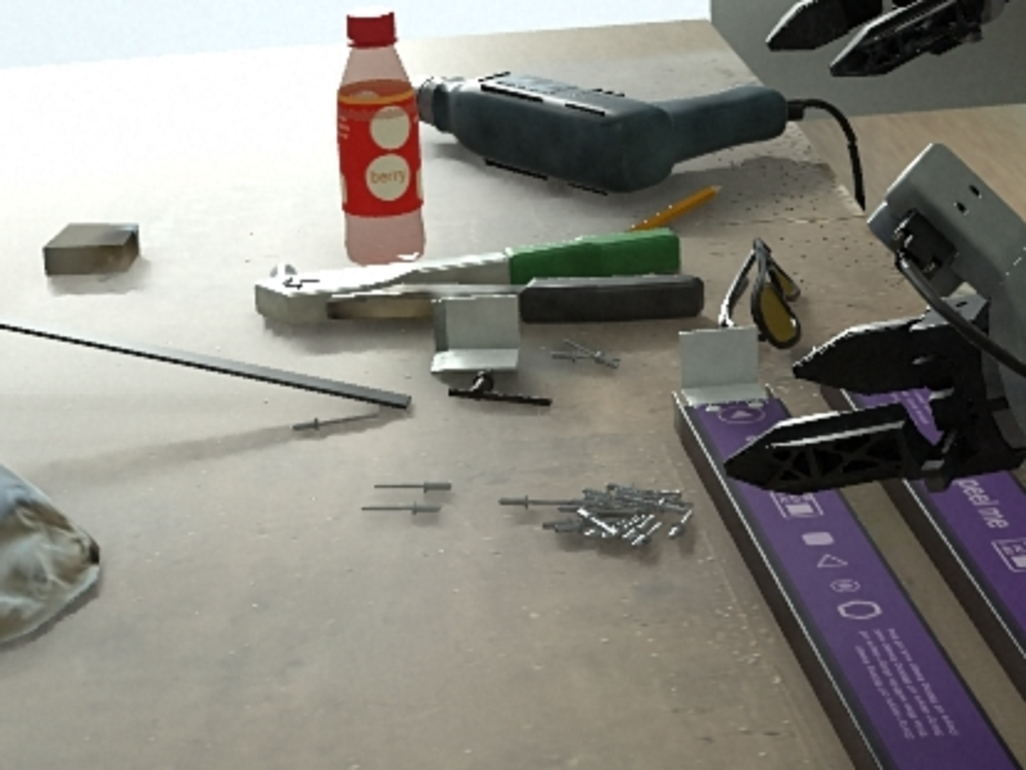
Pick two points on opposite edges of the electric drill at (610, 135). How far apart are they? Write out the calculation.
Physical size ~ 24.1 cm
Endpoints: (436, 127), (754, 143)
Size in pixels = sqrt((754 - 436)**2 + (143 - 127)**2) = 318 px
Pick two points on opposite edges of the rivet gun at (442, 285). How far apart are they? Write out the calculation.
Physical size ~ 24.6 cm
Endpoints: (255, 296), (656, 274)
Size in pixels = sqrt((656 - 255)**2 + (296 - 274)**2) = 402 px
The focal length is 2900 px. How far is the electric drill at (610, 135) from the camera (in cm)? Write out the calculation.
Depth = focal length * physical size / size in pixels = 2900 * 24.1 / 318 = 219.8 cm
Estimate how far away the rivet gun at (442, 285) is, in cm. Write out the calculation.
Depth = focal length * physical size / size in pixels = 2900 * 24.6 / 402 = 177.5 cm
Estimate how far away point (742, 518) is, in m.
1.392
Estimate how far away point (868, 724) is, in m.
1.180
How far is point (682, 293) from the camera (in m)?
1.735
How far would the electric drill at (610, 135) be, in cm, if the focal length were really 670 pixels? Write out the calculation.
Depth = focal length * physical size / size in pixels = 670 * 24.1 / 318 = 50.8 cm
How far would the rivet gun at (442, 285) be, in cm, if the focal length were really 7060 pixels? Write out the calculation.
Depth = focal length * physical size / size in pixels = 7060 * 24.6 / 402 = 432.0 cm
